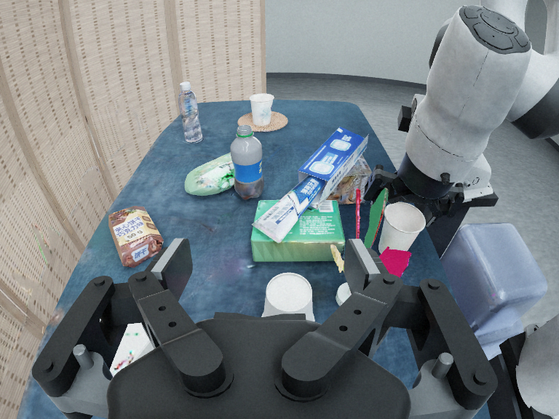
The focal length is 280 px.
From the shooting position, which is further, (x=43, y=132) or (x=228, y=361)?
(x=43, y=132)

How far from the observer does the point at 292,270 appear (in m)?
0.451

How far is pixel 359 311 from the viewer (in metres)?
0.082

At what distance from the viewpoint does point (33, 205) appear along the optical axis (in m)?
0.539

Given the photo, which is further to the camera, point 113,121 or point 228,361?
point 113,121

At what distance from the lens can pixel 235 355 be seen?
72 millimetres

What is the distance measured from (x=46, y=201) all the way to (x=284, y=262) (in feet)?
2.283

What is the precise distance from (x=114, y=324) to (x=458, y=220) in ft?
2.439

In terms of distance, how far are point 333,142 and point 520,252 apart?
46.5 cm

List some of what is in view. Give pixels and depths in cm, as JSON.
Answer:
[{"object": "clear water bottle", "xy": [192, 110], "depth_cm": 70.5}, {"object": "plastic bottle", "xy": [248, 155], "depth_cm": 49.9}, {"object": "colourful decoration", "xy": [375, 220], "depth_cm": 33.9}, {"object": "white paper cup", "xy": [258, 103], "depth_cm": 77.0}, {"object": "blue toothpaste box", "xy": [327, 163], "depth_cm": 49.6}]

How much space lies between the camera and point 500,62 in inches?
5.75

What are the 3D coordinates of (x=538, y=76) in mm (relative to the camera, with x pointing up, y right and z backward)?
(137, 267, -178)

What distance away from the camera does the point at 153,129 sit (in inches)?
44.68

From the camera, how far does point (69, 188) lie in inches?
29.30

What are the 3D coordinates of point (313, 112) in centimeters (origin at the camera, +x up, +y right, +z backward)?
(33.2, 11.6, -92.0)

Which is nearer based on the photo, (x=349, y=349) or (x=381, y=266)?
(x=349, y=349)

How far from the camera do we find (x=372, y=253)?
0.136 meters

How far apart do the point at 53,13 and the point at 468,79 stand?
1.075 metres
